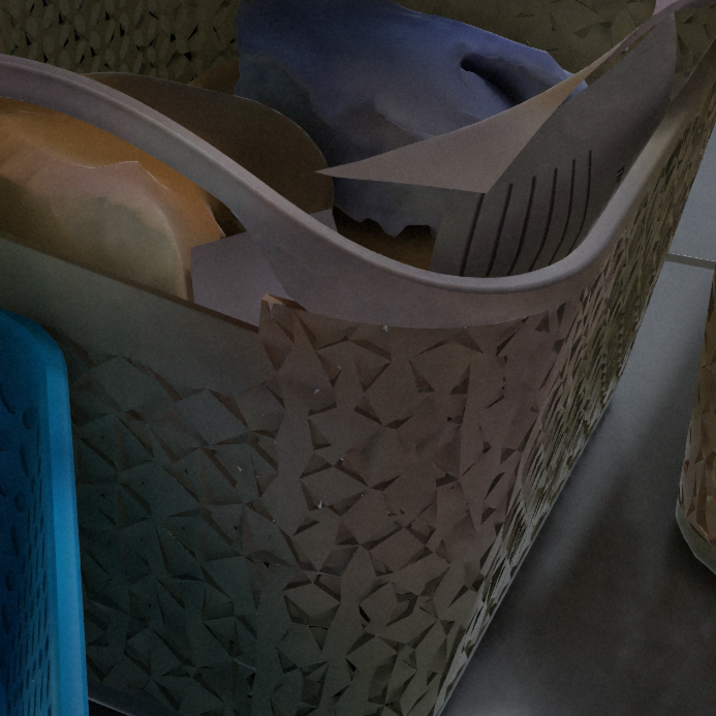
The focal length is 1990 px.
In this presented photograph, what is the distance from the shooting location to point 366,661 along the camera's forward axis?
25.6 centimetres

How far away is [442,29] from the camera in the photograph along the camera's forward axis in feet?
1.08

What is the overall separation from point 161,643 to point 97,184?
61 mm

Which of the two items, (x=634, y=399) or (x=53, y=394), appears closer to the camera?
(x=53, y=394)

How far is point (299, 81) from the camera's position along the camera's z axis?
0.32 meters

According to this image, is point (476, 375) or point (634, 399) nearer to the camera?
point (476, 375)

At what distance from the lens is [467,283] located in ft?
0.72

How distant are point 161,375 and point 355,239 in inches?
3.94

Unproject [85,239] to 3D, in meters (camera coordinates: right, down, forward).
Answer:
(-0.036, -0.016, 0.263)

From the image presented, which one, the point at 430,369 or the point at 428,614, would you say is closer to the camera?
the point at 430,369

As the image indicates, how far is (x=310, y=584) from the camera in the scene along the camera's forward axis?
0.807 feet

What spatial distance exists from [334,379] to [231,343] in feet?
0.04

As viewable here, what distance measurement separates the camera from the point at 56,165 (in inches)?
10.61

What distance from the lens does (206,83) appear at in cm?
36.0

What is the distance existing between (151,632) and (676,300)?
0.587ft

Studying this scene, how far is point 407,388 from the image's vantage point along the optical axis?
22.8 centimetres

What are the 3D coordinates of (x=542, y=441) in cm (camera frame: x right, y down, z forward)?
(2.5, 1.1, 26.8)
